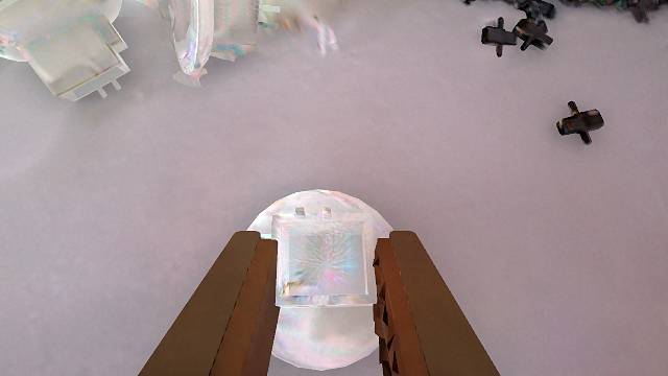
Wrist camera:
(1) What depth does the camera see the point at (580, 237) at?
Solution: 9.2 centimeters or so.
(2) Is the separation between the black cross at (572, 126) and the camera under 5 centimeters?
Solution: No
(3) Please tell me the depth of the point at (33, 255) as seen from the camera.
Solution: Estimated at 9.1 centimeters.
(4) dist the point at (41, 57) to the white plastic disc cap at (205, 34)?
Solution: Around 3.9 centimeters.
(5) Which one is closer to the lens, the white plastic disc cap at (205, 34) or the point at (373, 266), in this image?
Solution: The point at (373, 266) sits closer.
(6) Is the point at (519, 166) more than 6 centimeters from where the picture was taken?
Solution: Yes
